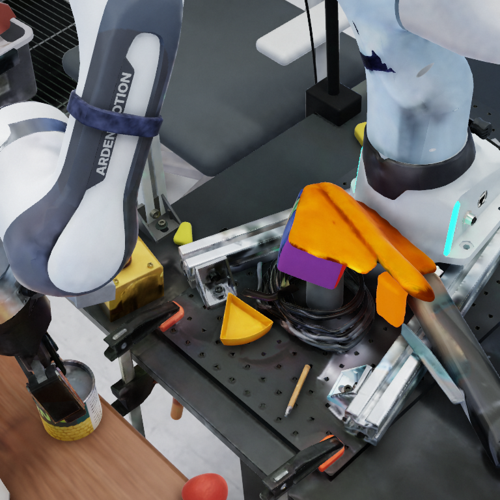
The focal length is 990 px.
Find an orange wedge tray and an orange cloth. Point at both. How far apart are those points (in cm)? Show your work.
Orange wedge tray: pixel (244, 322), depth ≈ 116.6 cm
Orange cloth: pixel (372, 242), depth ≈ 107.1 cm
Difference in the image plane ≈ 16.8 cm
Depth difference = 116.6 − 107.1 = 9.5 cm
Total distance = √(difference in the image plane² + depth difference²) = √(16.8² + 9.5²) = 19.3 cm
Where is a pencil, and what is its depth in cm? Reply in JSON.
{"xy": [294, 398], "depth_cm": 109.0}
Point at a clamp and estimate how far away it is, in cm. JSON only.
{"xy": [140, 325], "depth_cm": 113.6}
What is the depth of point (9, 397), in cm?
107.3
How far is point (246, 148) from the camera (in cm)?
178.1
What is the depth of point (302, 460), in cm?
100.3
